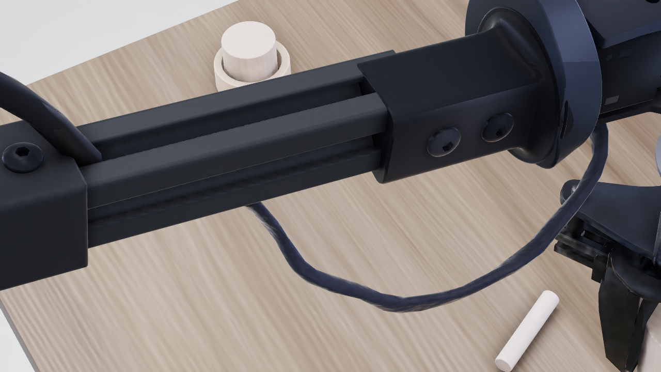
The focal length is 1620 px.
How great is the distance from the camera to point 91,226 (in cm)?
36.0

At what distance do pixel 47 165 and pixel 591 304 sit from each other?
47.6 centimetres

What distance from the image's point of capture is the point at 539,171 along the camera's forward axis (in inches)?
33.06

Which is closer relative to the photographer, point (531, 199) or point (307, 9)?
point (531, 199)

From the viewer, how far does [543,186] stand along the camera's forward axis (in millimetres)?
833

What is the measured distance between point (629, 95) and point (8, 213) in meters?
0.166

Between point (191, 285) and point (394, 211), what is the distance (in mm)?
111

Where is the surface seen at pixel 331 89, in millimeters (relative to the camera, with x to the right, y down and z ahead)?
(0, -23, 386)

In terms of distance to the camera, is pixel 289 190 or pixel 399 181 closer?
pixel 289 190

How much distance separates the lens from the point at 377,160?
1.273ft

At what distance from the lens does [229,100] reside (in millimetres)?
374

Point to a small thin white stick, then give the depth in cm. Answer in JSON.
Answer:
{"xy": [531, 319], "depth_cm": 76.6}

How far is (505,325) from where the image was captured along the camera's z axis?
77.6cm

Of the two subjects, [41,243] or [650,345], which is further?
[650,345]

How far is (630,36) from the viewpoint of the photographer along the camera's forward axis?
1.295 feet

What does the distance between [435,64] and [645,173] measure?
0.468 meters

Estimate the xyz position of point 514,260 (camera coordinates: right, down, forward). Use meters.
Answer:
(0.049, 0.020, 0.428)

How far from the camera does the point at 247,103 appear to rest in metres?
0.374
